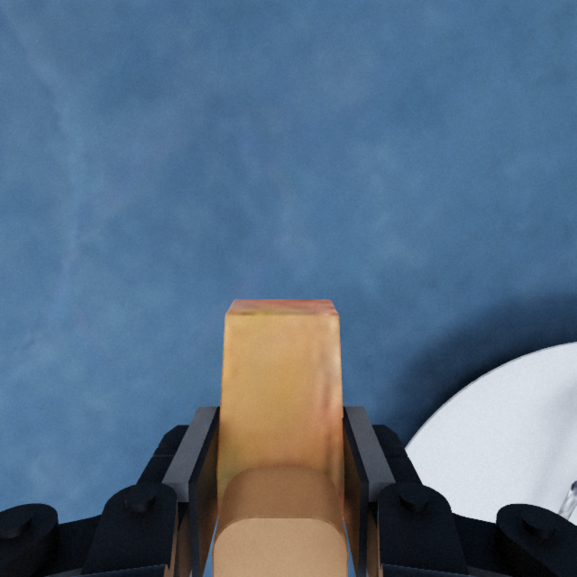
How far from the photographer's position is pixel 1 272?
194 millimetres

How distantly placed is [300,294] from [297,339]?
0.273 feet

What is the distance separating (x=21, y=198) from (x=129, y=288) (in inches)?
2.28

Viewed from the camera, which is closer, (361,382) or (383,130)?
(383,130)

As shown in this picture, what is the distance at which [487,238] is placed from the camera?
196mm

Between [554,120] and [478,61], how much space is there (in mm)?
41

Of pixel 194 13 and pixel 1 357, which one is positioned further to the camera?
pixel 1 357

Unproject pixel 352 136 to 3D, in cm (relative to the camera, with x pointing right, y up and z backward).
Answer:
(2.7, 6.4, -18.7)

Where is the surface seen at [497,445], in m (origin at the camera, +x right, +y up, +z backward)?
(0.098, -0.074, -0.210)

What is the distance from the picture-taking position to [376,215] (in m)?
0.194

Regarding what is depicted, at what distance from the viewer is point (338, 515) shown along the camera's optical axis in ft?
0.309

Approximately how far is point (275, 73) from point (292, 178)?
0.042 metres

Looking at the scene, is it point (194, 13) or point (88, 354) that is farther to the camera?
point (88, 354)

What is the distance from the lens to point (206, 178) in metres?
0.189

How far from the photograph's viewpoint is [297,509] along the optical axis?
0.296 feet

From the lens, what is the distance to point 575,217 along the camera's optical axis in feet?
0.642

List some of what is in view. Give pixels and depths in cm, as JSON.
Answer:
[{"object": "orange block", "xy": [284, 517], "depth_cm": 8.8}]

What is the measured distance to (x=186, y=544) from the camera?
0.082 m
